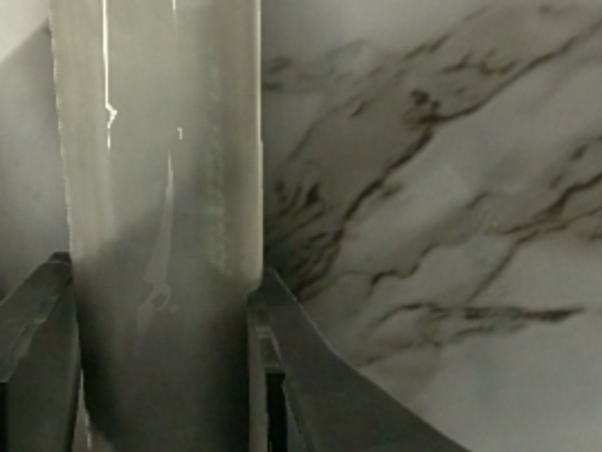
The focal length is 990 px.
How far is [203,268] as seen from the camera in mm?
127

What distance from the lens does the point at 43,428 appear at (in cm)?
11.7

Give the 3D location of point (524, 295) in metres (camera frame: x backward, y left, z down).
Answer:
(-0.150, -0.033, 0.011)

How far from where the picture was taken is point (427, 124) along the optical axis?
0.469 ft

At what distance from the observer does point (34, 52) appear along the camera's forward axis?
0.478 feet

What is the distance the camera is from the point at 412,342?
0.507 feet

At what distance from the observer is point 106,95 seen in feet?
0.392

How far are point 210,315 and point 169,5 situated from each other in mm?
40

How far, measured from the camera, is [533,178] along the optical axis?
144 mm

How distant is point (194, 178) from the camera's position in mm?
123

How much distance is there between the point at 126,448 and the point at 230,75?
0.177 feet

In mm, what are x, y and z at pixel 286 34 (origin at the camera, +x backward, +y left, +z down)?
(-141, 2, -27)

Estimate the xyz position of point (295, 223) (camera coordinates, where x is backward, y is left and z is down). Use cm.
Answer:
(-15.0, 0.1, 0.0)

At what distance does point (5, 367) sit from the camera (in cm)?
9.8
